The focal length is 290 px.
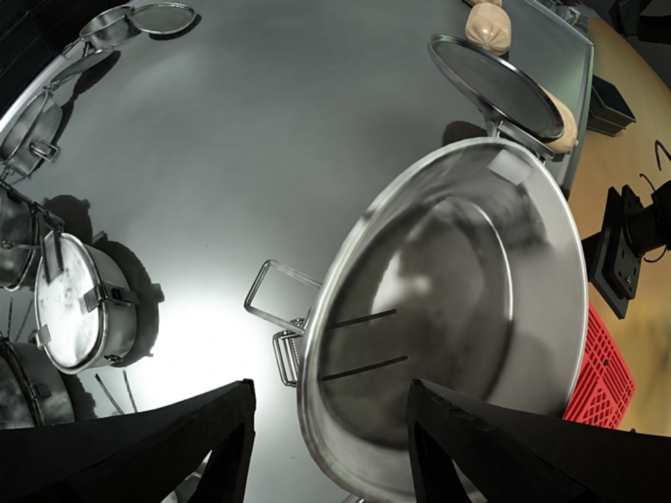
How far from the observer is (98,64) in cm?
38.2

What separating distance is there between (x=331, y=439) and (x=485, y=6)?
704 mm

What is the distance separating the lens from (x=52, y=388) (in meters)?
0.210

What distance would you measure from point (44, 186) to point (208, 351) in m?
0.418

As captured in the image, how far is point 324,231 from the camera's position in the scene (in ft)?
1.010

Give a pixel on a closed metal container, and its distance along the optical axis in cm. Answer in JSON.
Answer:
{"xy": [80, 298], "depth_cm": 20.7}

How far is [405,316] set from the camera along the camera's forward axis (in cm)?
15.1

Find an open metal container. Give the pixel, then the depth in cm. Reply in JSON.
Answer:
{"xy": [31, 135], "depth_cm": 27.0}

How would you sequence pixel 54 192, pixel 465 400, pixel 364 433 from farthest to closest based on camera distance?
pixel 54 192, pixel 364 433, pixel 465 400

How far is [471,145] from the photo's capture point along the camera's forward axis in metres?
0.112

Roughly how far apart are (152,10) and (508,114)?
69.3 centimetres

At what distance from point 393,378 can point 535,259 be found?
10.3cm

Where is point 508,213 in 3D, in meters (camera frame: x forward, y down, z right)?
(0.150, -0.023, 0.102)

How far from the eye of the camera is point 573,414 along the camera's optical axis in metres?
0.851

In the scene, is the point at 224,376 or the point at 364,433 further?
the point at 224,376

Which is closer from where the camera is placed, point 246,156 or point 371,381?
point 371,381

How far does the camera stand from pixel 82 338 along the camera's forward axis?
0.649ft

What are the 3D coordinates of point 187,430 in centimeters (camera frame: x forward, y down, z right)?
(3.7, 3.0, -2.5)

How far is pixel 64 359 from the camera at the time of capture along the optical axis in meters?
0.190
